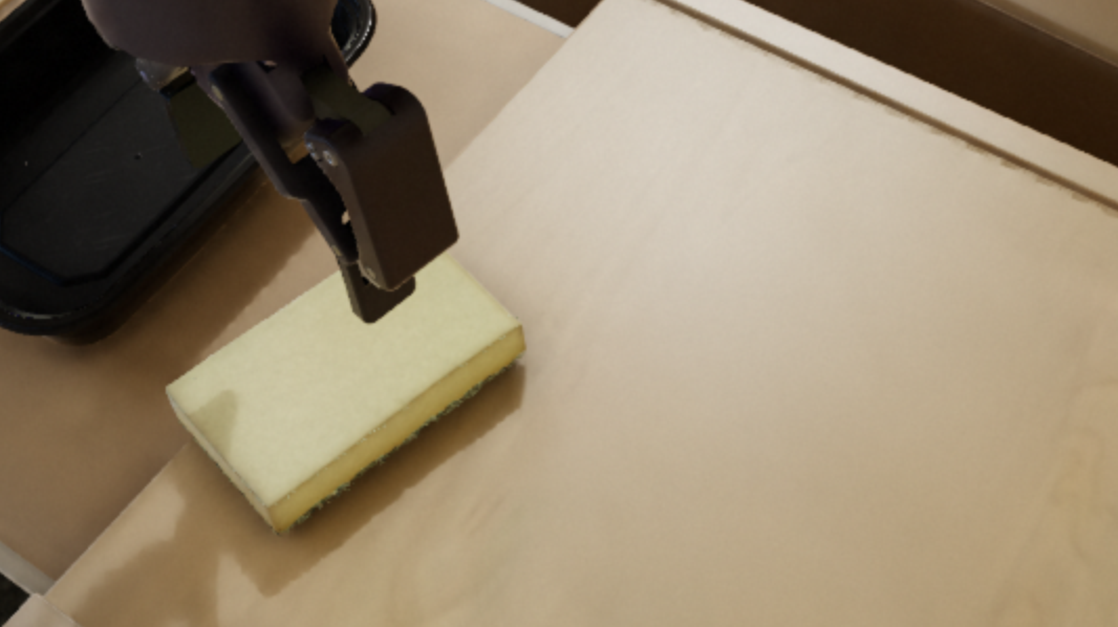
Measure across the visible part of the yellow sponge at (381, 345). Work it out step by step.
Physical size ~ 11.6 cm
Edges: (218, 467), (473, 277)
Apparent size = sqrt((473 - 218)**2 + (467 - 277)**2) = 318 px
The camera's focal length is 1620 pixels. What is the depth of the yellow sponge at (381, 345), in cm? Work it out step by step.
Distance from the camera = focal length * physical size / apparent size = 1620 * 11.6 / 318 = 59.1 cm
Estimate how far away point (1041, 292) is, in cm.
61.8
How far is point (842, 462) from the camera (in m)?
0.580
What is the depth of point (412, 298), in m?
0.601
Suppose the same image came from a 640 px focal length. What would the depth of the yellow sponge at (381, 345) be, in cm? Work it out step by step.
Distance from the camera = focal length * physical size / apparent size = 640 * 11.6 / 318 = 23.3 cm
